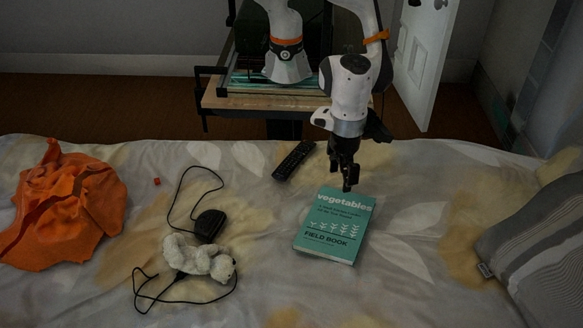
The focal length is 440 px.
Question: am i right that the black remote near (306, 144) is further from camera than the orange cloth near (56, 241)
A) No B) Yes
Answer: B)

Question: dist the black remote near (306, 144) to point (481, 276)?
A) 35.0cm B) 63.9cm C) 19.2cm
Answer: B)

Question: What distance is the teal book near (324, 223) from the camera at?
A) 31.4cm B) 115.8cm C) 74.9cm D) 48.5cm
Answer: B)

